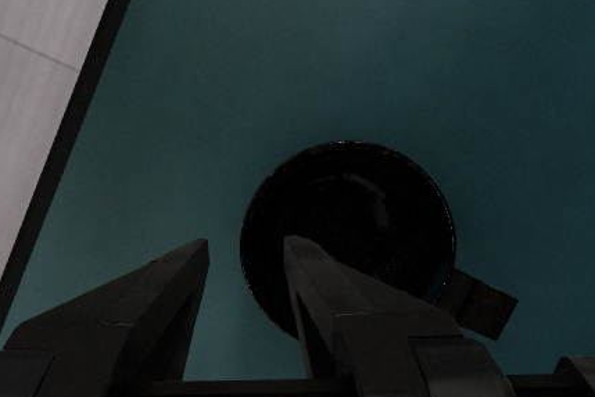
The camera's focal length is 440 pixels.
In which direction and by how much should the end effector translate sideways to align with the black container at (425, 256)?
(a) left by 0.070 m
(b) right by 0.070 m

b

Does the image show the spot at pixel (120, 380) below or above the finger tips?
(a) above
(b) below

b

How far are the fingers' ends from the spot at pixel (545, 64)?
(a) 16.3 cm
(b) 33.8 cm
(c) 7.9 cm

a

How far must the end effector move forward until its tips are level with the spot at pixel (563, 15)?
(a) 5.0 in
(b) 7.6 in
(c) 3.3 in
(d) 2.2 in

c

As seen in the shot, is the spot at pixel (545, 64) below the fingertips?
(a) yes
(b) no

b

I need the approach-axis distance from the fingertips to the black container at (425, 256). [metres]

0.006 m

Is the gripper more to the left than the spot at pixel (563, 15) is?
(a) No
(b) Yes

b

